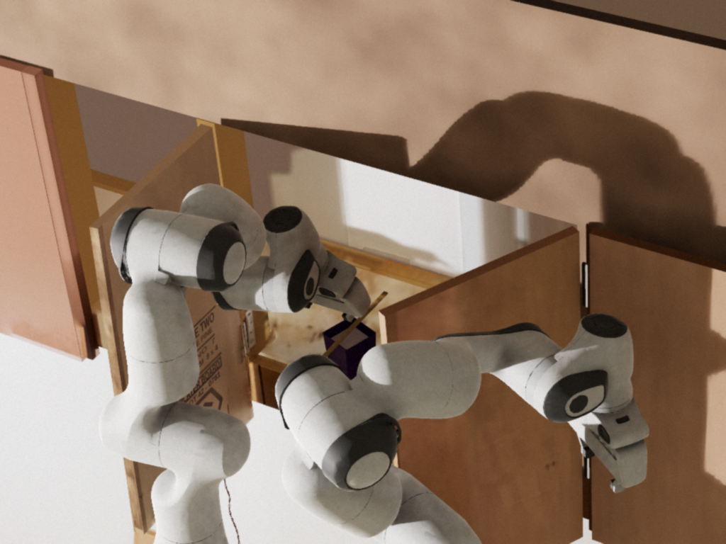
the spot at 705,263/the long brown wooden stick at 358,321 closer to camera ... The spot at 705,263.
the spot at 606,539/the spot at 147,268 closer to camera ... The spot at 147,268.
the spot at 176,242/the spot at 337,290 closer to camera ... The spot at 176,242.
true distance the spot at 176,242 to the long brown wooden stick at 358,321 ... 3 feet.
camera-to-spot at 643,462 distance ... 10 feet.
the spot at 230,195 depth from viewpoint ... 10 feet.
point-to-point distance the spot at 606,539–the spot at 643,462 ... 2 feet.
